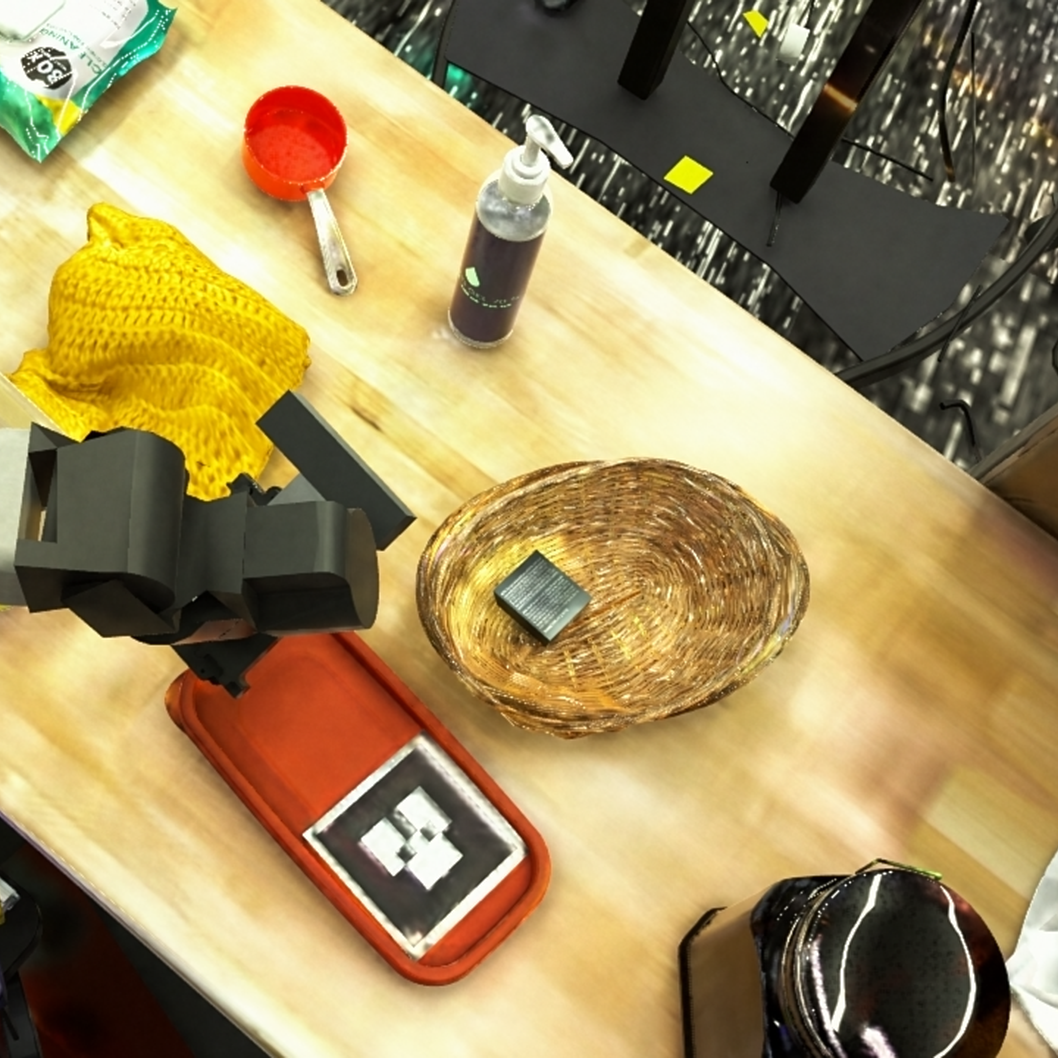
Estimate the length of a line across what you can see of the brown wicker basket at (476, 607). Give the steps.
Real size ≈ 16.3 cm
Edge pixels: (557, 473), (656, 719)
Apparent size = √((656 − 557)² + (719 − 473)²) = 265 px
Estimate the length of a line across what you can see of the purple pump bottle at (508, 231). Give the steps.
Real size ≈ 4.7 cm
Edge pixels: (471, 218), (542, 243)
Apparent size = √((542 − 471)² + (243 − 218)²) = 75 px
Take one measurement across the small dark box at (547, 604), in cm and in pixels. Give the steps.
Real size ≈ 4.8 cm
Edge pixels: (513, 570), (568, 625)
Apparent size = √((568 − 513)² + (625 − 570)²) = 78 px
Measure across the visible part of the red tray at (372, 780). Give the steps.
Real size ≈ 12.0 cm
Edge pixels: (289, 856), (439, 720)
Apparent size = √((439 − 289)² + (856 − 720)²) = 202 px
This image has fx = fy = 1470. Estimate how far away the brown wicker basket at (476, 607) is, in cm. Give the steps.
Depth = focal length × real size ÷ apparent size = 1470 × 16.3 ÷ 265 = 90.4 cm
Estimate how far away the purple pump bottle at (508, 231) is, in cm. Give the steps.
Depth = focal length × real size ÷ apparent size = 1470 × 4.7 ÷ 75 = 92.1 cm
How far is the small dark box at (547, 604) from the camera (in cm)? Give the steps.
Depth = focal length × real size ÷ apparent size = 1470 × 4.8 ÷ 78 = 90.5 cm
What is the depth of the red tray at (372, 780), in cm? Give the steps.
Depth = focal length × real size ÷ apparent size = 1470 × 12.0 ÷ 202 = 87.3 cm
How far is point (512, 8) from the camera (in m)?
2.12
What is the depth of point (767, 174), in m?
2.07
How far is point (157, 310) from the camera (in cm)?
91.3
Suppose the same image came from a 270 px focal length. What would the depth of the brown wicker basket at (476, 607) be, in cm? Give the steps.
Depth = focal length × real size ÷ apparent size = 270 × 16.3 ÷ 265 = 16.6 cm
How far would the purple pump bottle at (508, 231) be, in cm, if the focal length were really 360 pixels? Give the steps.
Depth = focal length × real size ÷ apparent size = 360 × 4.7 ÷ 75 = 22.6 cm
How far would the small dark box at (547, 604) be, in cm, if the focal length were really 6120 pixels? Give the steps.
Depth = focal length × real size ÷ apparent size = 6120 × 4.8 ÷ 78 = 376.6 cm
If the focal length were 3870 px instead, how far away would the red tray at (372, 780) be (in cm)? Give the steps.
Depth = focal length × real size ÷ apparent size = 3870 × 12.0 ÷ 202 = 229.9 cm
